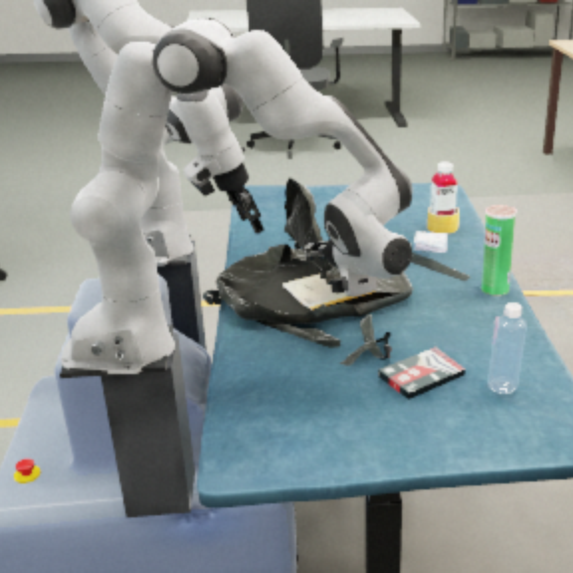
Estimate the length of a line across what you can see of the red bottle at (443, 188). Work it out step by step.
Physical span ≈ 11.4 cm
Edge pixels: (442, 214), (445, 173)
Span in pixels = sqrt((445 - 442)^2 + (214 - 173)^2) = 41 px
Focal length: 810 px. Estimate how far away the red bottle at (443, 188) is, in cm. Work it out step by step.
Distance = focal length * physical span / span in pixels = 810 * 11.4 / 41 = 225.2 cm
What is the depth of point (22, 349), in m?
3.15
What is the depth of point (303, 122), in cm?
138.2
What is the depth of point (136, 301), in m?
1.57
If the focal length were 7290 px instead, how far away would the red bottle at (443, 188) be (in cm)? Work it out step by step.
Distance = focal length * physical span / span in pixels = 7290 * 11.4 / 41 = 2027.0 cm
